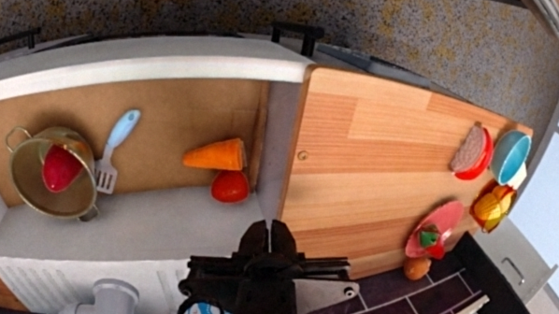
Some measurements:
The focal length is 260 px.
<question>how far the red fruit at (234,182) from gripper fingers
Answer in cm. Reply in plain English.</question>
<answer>It measures 8.4 cm.</answer>
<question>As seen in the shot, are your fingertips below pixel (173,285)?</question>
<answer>No.</answer>
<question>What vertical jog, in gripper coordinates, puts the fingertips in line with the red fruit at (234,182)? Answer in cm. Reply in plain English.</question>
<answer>You'd move 1.4 cm up.</answer>
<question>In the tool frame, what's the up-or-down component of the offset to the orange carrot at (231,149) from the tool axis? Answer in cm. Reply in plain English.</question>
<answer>Nudge it 4.9 cm up.</answer>
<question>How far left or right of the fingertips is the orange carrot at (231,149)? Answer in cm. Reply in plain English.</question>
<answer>That's 3.8 cm to the left.</answer>
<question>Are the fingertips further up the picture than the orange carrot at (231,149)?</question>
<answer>No.</answer>
